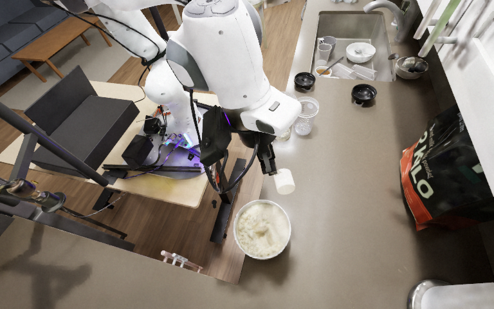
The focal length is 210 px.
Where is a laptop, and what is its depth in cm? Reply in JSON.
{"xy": [49, 112], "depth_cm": 103.8}
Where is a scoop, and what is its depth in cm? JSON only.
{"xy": [283, 187], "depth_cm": 49.4}
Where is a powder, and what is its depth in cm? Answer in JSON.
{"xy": [265, 219], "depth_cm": 61.7}
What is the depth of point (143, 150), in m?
0.91
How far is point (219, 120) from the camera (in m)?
0.39
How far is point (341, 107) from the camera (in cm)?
91.4
